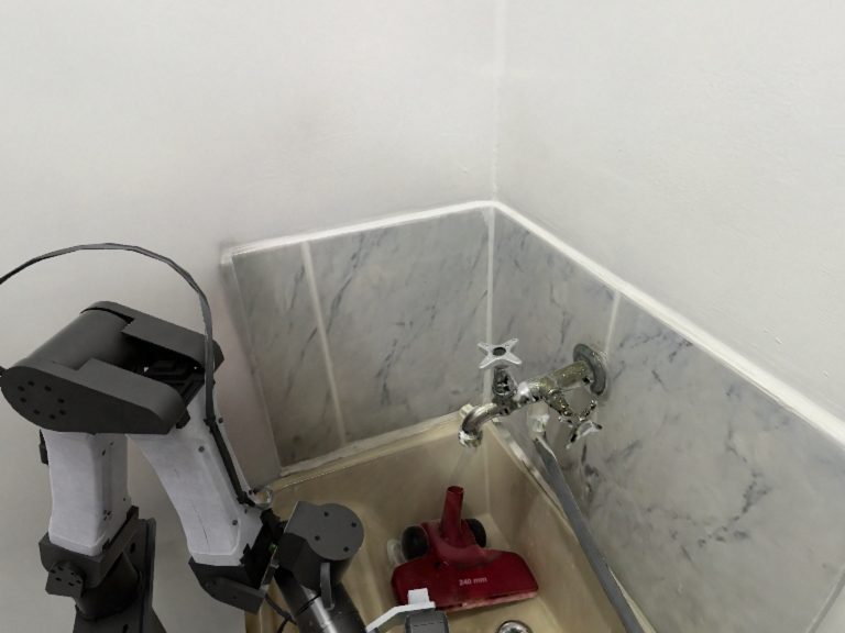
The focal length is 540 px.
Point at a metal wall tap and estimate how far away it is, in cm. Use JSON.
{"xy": [514, 399], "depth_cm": 52.7}
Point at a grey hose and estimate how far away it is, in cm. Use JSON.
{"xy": [606, 584], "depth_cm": 56.4}
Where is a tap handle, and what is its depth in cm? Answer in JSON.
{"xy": [504, 355], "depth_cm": 50.1}
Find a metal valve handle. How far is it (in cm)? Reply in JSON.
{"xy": [580, 423], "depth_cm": 48.7}
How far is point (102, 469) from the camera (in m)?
0.472
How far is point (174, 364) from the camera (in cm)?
44.6
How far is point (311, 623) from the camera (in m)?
0.503
